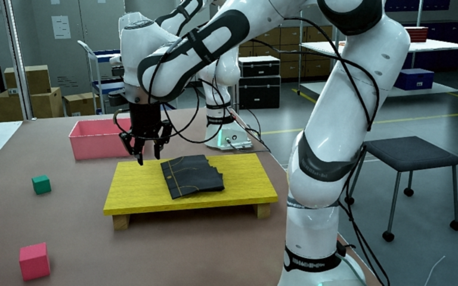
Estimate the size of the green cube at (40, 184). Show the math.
Physical size ≈ 6.5 cm
Endpoints: (39, 176), (43, 193)
Apparent size = √((43 - 39)² + (193 - 176)²) = 17 px
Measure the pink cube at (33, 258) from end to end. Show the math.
Physical size ≈ 8.5 cm
Endpoints: (30, 245), (38, 277)
Apparent size = √((38 - 30)² + (277 - 245)²) = 33 px
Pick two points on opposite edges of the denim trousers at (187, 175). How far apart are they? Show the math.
Physical size ≈ 17.5 cm
Endpoints: (165, 180), (217, 170)
Apparent size = √((217 - 165)² + (180 - 170)²) = 53 px
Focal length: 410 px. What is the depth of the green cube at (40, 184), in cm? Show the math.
Distance = focal length · physical size / apparent size = 410 · 6.5 / 17 = 156.8 cm
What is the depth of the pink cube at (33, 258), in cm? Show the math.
Distance = focal length · physical size / apparent size = 410 · 8.5 / 33 = 105.6 cm
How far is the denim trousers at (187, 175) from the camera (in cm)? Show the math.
Distance = focal length · physical size / apparent size = 410 · 17.5 / 53 = 135.4 cm
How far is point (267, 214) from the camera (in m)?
1.29
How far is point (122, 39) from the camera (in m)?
0.88
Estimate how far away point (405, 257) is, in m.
2.33
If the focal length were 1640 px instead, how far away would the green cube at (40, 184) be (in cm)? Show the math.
Distance = focal length · physical size / apparent size = 1640 · 6.5 / 17 = 627.1 cm
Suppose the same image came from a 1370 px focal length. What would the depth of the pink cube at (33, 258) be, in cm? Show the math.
Distance = focal length · physical size / apparent size = 1370 · 8.5 / 33 = 352.9 cm
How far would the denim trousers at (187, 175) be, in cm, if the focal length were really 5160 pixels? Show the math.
Distance = focal length · physical size / apparent size = 5160 · 17.5 / 53 = 1703.8 cm
